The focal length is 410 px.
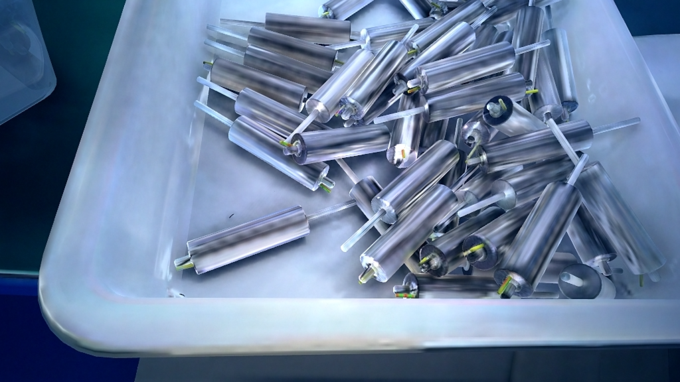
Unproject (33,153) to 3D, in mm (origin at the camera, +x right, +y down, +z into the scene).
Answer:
(-148, -18, 198)

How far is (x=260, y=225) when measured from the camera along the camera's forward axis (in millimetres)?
175

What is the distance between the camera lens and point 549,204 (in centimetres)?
16.0

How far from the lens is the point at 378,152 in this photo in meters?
0.221

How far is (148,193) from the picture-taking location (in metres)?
0.161

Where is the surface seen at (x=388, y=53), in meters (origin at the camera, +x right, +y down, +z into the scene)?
(0.025, -0.072, 0.215)

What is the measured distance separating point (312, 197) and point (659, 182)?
0.519 ft

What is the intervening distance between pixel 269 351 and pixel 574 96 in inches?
8.12

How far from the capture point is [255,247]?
173mm

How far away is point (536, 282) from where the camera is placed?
0.145 m

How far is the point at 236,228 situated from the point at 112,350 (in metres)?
0.069

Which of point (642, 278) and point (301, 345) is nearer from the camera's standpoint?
point (301, 345)

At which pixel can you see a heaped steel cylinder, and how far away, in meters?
[388,211], 0.176 meters

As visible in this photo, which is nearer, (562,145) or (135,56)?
(135,56)

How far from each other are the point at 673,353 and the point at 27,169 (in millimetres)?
1296

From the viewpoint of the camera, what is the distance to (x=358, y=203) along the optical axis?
0.194 meters

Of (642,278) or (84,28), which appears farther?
(84,28)

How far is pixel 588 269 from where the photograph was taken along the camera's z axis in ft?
0.503
